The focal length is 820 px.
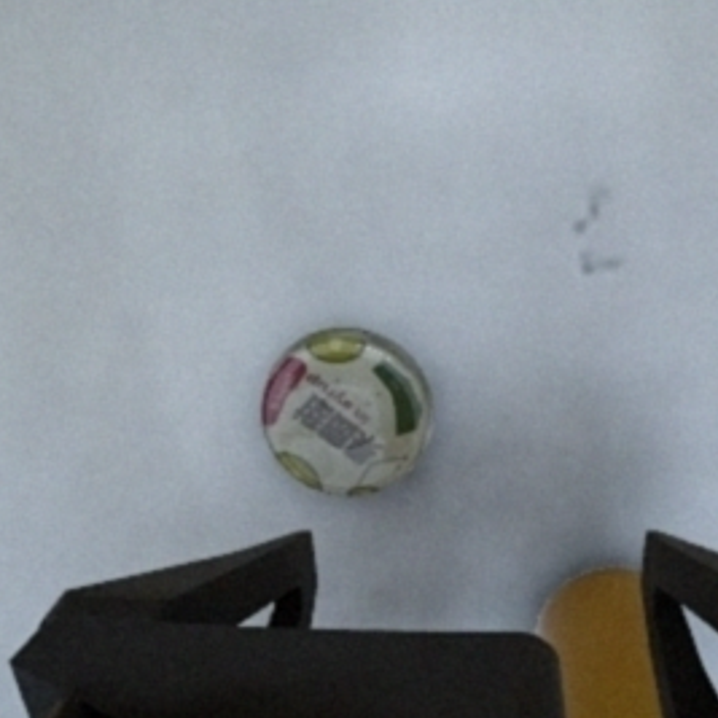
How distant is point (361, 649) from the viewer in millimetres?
93

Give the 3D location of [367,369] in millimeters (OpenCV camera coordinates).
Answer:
(3, 3, 263)

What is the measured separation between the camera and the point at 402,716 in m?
0.082

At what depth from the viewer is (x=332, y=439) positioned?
27.4 centimetres

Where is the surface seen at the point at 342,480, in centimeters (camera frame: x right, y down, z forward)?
(-0.6, 4.1, 27.5)

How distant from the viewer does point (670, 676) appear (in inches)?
5.51

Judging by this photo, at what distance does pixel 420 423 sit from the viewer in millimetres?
264

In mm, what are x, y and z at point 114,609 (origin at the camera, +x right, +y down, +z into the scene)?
(-34, 32, 104)

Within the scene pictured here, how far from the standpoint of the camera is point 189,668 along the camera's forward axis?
94mm

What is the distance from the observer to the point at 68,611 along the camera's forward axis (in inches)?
4.07

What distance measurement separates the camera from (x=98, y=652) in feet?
0.319

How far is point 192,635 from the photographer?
9.8 centimetres
